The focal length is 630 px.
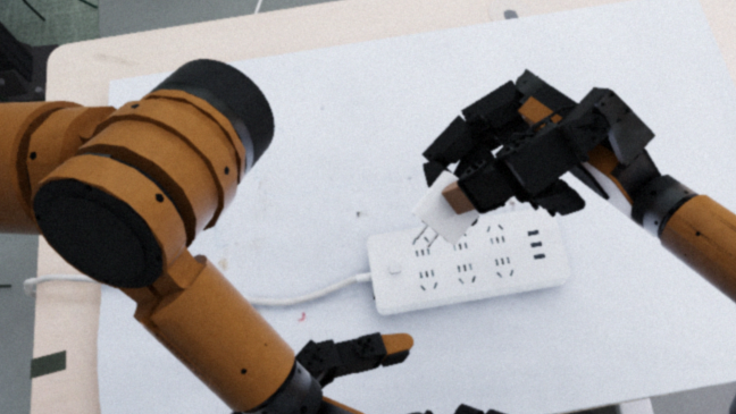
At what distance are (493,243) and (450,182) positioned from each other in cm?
17.0

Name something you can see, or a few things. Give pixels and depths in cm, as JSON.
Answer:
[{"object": "white usb wall charger", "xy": [438, 211], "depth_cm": 53.8}]

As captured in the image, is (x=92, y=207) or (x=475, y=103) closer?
(x=92, y=207)

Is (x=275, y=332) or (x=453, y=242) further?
(x=453, y=242)

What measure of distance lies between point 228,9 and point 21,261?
0.82m

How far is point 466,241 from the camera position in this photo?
68.3 centimetres

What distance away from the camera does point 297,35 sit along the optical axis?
87.2 cm

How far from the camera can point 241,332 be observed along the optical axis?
35.7 cm

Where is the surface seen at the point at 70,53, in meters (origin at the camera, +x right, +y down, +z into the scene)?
(-0.404, -0.209, 0.889)

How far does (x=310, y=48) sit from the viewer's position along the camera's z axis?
0.86 meters

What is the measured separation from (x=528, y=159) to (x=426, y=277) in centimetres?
25.8

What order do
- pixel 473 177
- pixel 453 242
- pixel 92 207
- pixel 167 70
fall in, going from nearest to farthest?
pixel 92 207
pixel 473 177
pixel 453 242
pixel 167 70

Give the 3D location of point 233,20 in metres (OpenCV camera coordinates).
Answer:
(-0.185, -0.258, 0.890)

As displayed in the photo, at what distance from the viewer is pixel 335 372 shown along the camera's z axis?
51.5 cm

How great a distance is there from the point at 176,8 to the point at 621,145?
1.57 meters

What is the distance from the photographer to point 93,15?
176.2 cm

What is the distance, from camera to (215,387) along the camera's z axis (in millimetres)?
364

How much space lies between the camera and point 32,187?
0.37 meters
